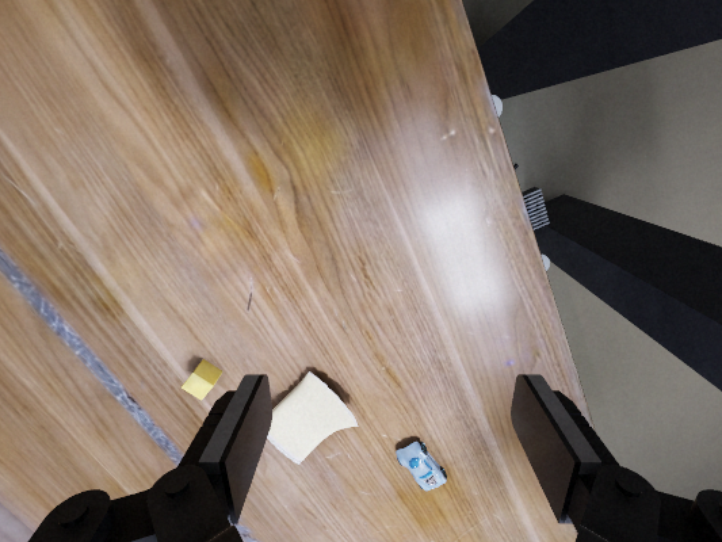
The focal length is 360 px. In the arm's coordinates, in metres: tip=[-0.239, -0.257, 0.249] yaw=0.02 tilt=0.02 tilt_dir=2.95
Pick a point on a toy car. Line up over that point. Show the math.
Toy car: at (416, 460)
Spot straight below the gripper: (385, 231)
Error right in the image ≈ 0.037 m
Error up in the image ≈ -0.261 m
Image right, in the arm's axes = (cos(yaw), sin(yaw)) = (cos(0.02), sin(0.02)) = (1.000, 0.020)
Image up, in the arm's axes = (-sin(yaw), cos(yaw)) = (-0.020, 1.000)
Move = error right * image right + error up * image up = 0.037 * (1.000, 0.020) + (-0.261) * (-0.020, 1.000) = (0.042, -0.260) m
Target = tip + move = (-0.239, -0.257) + (0.042, -0.260) = (-0.197, -0.517) m
Length of the move = sqrt(0.042^2 + (-0.260)^2) = 0.263 m
Lined up already (within 0.02 m)? 0.263 >= 0.02, so no
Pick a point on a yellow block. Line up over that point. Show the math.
Yellow block: at (199, 378)
Spot straight below the gripper: (385, 231)
Error right in the image ≈ -0.189 m
Error up in the image ≈ -0.148 m
Image right, in the arm's axes = (cos(yaw), sin(yaw)) = (cos(0.02), sin(0.02)) = (1.000, 0.020)
Image up, in the arm's axes = (-sin(yaw), cos(yaw)) = (-0.020, 1.000)
Move = error right * image right + error up * image up = -0.189 * (1.000, 0.020) + (-0.148) * (-0.020, 1.000) = (-0.186, -0.152) m
Target = tip + move = (-0.239, -0.257) + (-0.186, -0.152) = (-0.425, -0.409) m
Length of the move = sqrt((-0.186)^2 + (-0.152)^2) = 0.240 m
Lined up already (within 0.02 m)? 0.240 >= 0.02, so no
